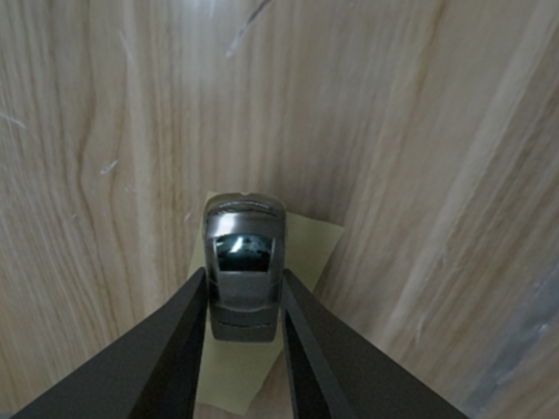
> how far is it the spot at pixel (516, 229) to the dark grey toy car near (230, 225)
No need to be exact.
0.17 metres
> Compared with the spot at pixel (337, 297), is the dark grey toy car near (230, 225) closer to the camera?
yes
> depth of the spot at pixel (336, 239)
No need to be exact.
0.17 metres
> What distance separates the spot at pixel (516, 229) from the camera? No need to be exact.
0.18 metres
